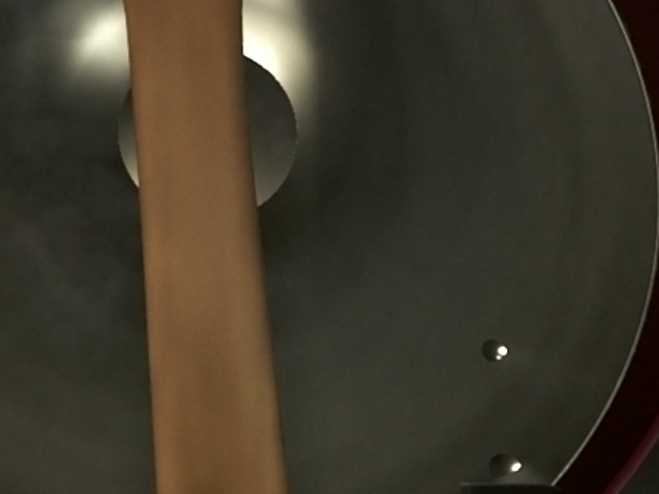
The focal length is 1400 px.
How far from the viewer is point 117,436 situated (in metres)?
0.231

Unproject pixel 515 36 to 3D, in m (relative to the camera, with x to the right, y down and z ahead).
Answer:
(0.028, -0.031, 0.209)

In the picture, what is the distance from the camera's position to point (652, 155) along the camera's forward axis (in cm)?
18.3

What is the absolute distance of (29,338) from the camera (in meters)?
0.231

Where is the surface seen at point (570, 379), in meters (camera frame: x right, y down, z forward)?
(0.036, 0.020, 0.205)

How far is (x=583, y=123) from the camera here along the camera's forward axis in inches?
8.01

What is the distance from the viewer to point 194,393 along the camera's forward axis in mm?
183

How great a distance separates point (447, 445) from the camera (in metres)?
0.220

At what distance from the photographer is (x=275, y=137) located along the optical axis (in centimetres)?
23.9

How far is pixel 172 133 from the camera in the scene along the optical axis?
17.2 centimetres

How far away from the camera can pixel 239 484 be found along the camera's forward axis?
0.187 meters

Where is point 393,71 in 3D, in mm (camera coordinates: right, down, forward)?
(10, -28, 229)
